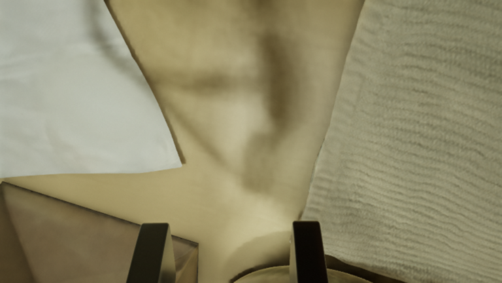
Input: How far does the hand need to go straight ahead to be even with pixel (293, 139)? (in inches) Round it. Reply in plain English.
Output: 6 inches.
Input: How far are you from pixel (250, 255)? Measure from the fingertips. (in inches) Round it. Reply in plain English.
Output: I'd put it at 10 inches.
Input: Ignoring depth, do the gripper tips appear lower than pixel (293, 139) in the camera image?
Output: Yes.
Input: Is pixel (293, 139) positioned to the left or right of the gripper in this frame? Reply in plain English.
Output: From what I can see, right.
